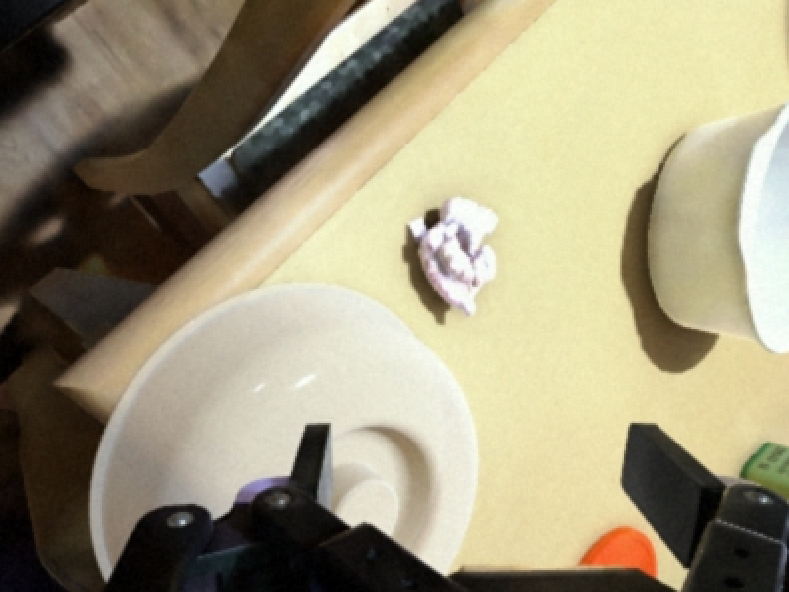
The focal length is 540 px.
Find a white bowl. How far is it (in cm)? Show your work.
Location: (728, 218)
Edge pixels: (728, 334), (774, 105)
Apparent span = sqrt((774 - 728)**2 + (334 - 105)**2) = 234 px
Physical span ~ 17.6 cm
Distance = focal length * physical span / apparent span = 540 * 17.6 / 234 = 40.6 cm
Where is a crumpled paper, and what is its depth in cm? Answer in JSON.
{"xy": [465, 268], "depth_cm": 30.0}
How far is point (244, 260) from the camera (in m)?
0.259
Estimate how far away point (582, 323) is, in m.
0.426
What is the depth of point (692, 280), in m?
0.433
